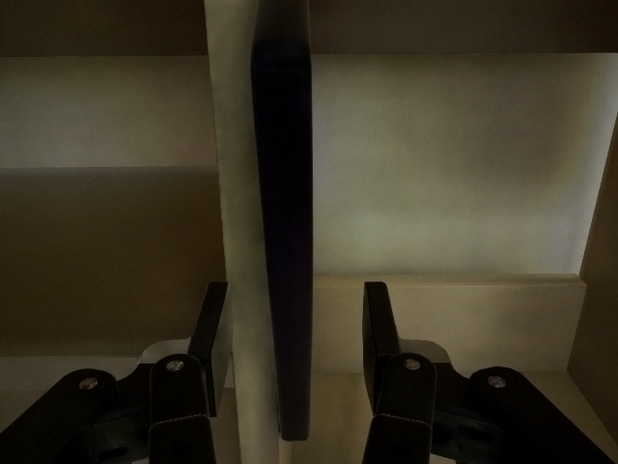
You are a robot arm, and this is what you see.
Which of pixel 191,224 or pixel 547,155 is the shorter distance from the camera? Pixel 191,224
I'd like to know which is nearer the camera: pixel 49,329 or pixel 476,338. Pixel 49,329
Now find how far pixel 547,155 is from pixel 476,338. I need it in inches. 6.9 inches
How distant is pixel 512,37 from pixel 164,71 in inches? 10.5 inches
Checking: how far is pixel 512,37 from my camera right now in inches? 14.9 inches
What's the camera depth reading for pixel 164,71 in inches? 17.0 inches
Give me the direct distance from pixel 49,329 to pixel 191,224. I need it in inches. 4.6 inches
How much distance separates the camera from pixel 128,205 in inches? 14.0 inches
